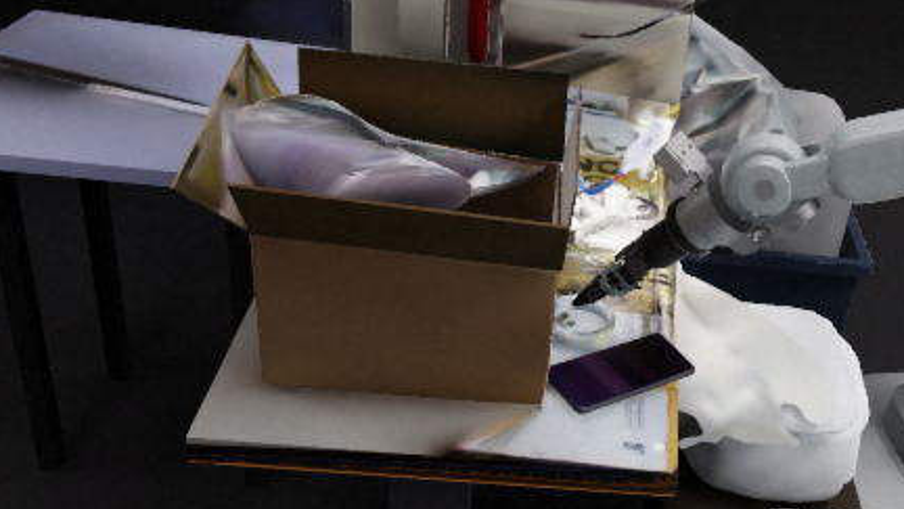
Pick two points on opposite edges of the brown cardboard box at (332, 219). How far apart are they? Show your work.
Actual size ≈ 33.9 cm
Endpoints: (201, 206), (566, 243)
Size in the image = √((566 − 201)² + (243 − 206)²) = 367 px
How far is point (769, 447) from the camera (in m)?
1.500
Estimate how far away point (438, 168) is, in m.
1.124
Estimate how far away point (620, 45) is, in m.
1.372
